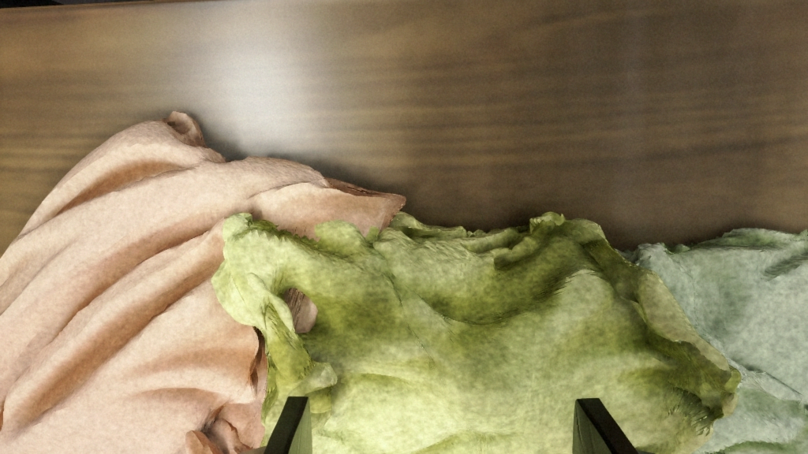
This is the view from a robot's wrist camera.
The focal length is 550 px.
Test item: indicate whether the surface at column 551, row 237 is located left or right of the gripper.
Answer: right
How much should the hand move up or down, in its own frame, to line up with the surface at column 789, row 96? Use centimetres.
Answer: up 10.8 cm
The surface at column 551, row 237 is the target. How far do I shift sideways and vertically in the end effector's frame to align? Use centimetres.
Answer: right 4.8 cm / up 5.1 cm
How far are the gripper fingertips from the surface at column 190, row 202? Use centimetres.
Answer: roughly 12.0 cm
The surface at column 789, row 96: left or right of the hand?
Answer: right
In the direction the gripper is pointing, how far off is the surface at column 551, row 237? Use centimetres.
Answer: roughly 4.4 cm
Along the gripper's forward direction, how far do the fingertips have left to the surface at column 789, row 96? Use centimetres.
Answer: roughly 5.6 cm
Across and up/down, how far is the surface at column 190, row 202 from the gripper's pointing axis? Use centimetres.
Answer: left 9.4 cm / up 6.7 cm
